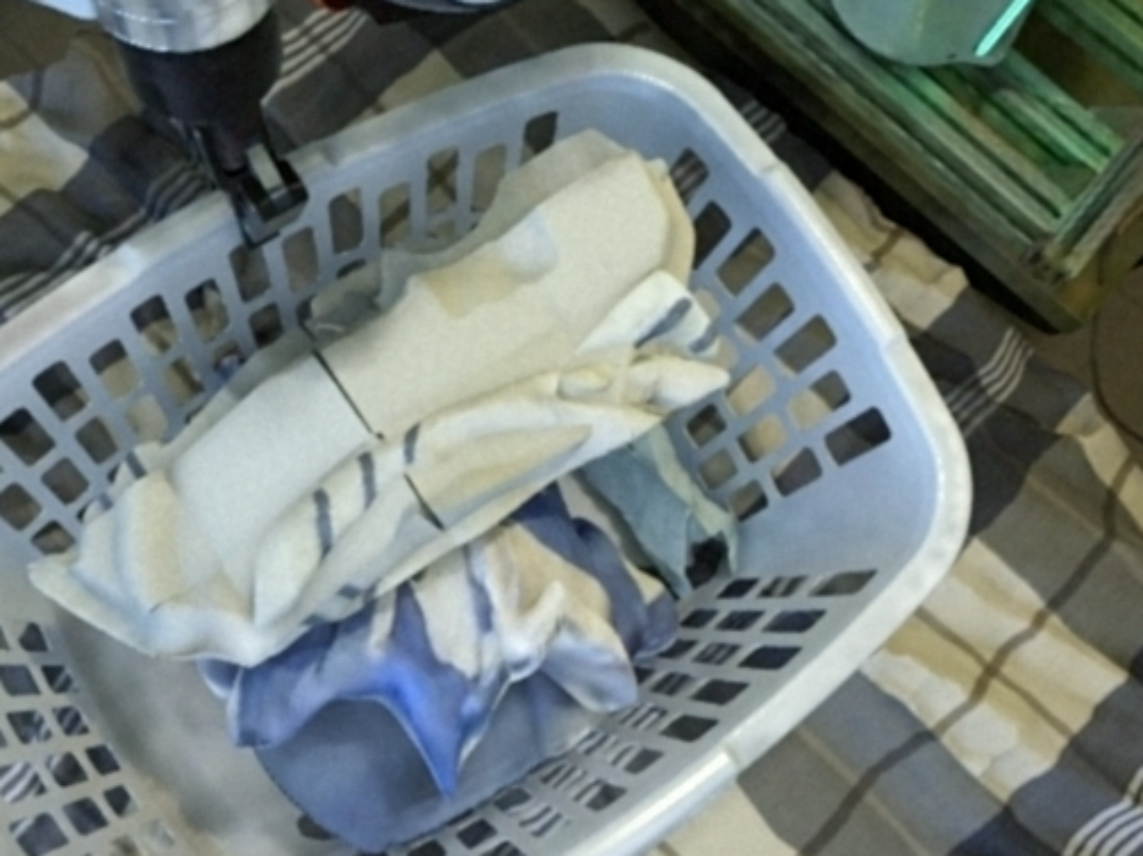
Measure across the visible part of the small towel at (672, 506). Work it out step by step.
True size ~ 5.9 cm
Edges: (634, 536), (697, 488)
Size in pixels = sqrt((697 - 634)**2 + (536 - 488)**2) = 79 px
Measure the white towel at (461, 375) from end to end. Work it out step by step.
True size ~ 40.6 cm
Edges: (80, 615), (692, 231)
Size in pixels = sqrt((692 - 80)**2 + (615 - 231)**2) = 722 px
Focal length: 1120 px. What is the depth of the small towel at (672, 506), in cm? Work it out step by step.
Depth = focal length * true size / size in pixels = 1120 * 5.9 / 79 = 83.6 cm
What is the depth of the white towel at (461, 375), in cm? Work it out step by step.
Depth = focal length * true size / size in pixels = 1120 * 40.6 / 722 = 63.0 cm
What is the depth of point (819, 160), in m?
0.99
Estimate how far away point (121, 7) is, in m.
0.44
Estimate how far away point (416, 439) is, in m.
0.57
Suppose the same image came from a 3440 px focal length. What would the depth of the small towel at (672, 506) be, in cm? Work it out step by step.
Depth = focal length * true size / size in pixels = 3440 * 5.9 / 79 = 256.9 cm
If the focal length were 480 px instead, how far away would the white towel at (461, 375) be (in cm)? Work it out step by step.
Depth = focal length * true size / size in pixels = 480 * 40.6 / 722 = 27.0 cm
